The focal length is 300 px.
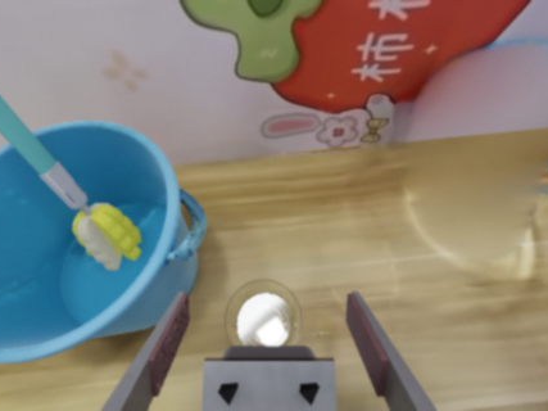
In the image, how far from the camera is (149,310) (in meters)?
0.274

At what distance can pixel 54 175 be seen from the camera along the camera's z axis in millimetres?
275

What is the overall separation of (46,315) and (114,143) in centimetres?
18.7

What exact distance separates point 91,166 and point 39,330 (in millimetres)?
166

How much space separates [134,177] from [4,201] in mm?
118

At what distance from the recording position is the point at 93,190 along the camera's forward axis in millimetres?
345

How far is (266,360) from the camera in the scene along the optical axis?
0.061 m

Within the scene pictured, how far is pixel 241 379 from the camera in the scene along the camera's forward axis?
60 millimetres

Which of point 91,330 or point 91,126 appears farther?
point 91,126

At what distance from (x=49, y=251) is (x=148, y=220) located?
0.361 feet

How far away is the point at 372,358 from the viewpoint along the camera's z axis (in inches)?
5.27

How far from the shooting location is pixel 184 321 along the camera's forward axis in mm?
166

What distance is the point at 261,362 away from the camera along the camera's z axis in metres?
0.061

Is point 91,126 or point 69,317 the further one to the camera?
point 69,317

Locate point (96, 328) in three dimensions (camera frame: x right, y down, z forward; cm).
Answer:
(-11.9, 8.2, 19.6)

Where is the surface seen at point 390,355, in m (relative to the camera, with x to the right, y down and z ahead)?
(0.049, 0.063, 0.125)

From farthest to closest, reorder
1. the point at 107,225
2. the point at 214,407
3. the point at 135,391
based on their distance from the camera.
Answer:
1. the point at 107,225
2. the point at 135,391
3. the point at 214,407
